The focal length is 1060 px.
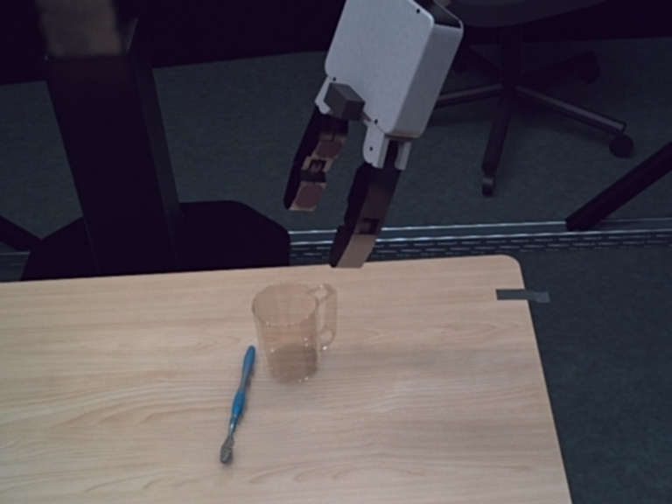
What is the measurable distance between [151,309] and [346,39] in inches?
18.71

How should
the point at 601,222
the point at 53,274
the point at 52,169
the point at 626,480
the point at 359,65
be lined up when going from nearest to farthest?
the point at 359,65
the point at 626,480
the point at 53,274
the point at 601,222
the point at 52,169

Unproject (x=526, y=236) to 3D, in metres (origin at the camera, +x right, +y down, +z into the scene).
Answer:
(0.426, -0.034, 2.363)

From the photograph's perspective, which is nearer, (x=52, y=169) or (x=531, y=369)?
(x=531, y=369)

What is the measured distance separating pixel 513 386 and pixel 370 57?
0.427 m

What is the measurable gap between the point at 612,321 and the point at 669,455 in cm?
35.9

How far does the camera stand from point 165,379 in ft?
4.204

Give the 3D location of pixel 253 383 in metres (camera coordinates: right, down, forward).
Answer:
(-0.099, 0.158, 1.266)

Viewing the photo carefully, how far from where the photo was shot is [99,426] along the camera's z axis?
1.230 m

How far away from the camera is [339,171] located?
2.696m

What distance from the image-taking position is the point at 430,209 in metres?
2.545

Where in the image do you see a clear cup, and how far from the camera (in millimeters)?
(293, 319), 1287 millimeters

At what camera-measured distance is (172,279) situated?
4.676 feet

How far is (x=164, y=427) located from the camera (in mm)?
1222

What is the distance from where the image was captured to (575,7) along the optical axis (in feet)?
7.760

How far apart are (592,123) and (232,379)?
5.315ft

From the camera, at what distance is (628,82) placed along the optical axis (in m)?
2.915

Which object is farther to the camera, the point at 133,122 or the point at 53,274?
the point at 53,274
